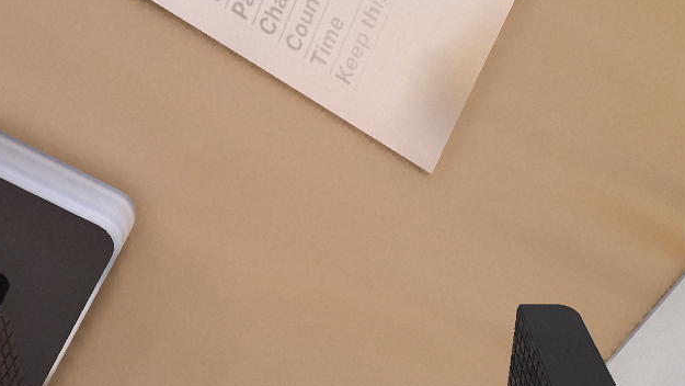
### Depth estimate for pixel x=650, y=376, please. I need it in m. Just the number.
0.203

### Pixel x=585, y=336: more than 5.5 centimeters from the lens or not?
yep

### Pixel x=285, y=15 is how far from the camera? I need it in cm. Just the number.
15.9

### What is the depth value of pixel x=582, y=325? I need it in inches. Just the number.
3.7

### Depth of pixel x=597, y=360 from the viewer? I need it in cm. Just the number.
8.8

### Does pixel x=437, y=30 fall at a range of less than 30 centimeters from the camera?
yep

